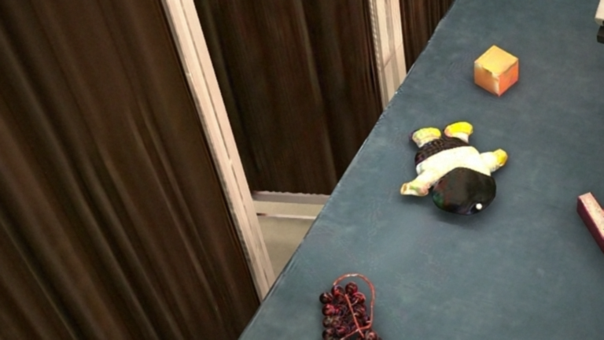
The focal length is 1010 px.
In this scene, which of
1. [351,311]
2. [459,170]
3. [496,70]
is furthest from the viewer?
[496,70]

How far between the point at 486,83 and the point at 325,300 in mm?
483

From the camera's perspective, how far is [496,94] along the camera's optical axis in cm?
167.1

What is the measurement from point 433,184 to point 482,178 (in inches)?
3.33

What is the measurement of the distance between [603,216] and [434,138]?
29.1 centimetres

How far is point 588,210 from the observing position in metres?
1.464

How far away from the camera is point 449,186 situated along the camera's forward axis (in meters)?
1.507

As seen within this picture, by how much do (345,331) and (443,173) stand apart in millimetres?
305

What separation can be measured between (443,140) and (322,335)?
0.375 metres

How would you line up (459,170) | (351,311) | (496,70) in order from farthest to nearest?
(496,70), (459,170), (351,311)

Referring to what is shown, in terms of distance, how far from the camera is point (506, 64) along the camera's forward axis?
64.86 inches

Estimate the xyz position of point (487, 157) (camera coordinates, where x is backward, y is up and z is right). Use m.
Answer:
(-1.559, 0.020, 0.288)

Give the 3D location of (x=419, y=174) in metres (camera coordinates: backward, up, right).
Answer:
(-1.566, -0.007, 0.183)

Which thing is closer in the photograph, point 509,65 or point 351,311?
point 351,311

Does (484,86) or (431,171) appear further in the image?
(484,86)

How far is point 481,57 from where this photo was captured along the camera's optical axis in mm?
1664

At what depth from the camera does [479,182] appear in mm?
1500

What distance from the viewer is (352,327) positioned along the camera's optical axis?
1.412 m

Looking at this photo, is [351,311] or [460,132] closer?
[351,311]

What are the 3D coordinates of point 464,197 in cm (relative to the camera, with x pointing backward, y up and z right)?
(-149.4, -4.1, 24.1)

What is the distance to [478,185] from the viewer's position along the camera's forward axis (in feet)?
4.912

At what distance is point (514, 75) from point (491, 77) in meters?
0.048

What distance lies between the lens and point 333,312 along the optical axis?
143.9cm
